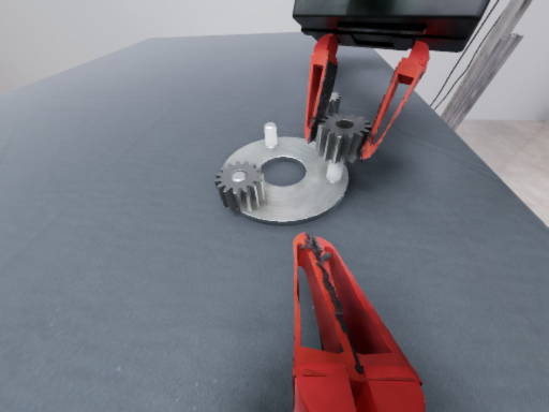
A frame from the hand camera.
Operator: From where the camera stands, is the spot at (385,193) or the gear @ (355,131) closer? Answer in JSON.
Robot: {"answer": "gear @ (355,131)"}
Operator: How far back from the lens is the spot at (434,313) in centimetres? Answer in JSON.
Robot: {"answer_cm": 12.4}
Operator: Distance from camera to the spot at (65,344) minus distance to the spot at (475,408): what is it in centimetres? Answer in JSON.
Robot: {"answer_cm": 2.5}
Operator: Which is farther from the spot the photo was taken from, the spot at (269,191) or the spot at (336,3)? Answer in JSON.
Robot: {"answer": "spot at (269,191)"}
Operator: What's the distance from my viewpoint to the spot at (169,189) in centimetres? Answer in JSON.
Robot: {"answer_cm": 21.1}
